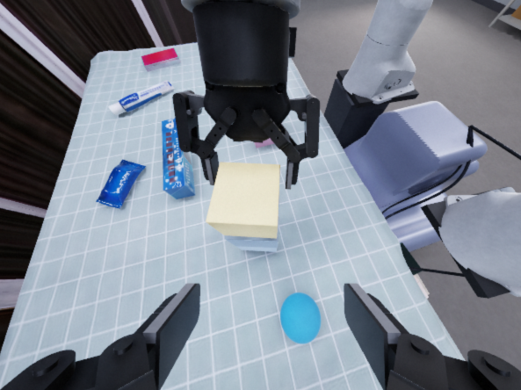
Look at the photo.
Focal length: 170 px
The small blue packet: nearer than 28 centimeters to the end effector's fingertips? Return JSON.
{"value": false}

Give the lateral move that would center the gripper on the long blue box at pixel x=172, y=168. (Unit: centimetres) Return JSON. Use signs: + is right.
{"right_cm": -21.8}

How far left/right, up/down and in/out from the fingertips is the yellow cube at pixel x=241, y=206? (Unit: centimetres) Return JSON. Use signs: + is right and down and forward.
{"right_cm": -3.1, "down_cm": -4.6, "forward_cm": 6.5}

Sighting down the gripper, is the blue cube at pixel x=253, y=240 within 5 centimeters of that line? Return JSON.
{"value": true}

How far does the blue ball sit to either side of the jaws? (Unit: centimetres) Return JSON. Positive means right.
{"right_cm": 3.6}

